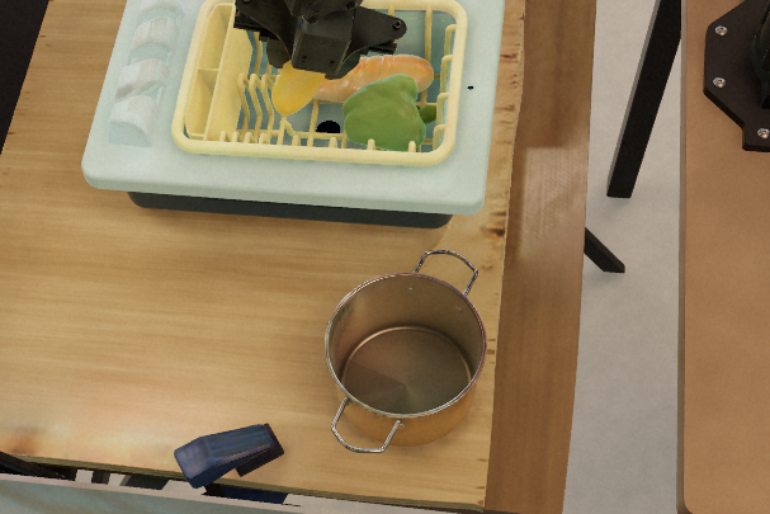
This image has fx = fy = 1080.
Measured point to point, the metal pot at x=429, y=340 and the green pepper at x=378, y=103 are 16.0 cm apart.
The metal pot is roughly 9.7 cm across.
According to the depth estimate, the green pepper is 70.9 cm from the camera.
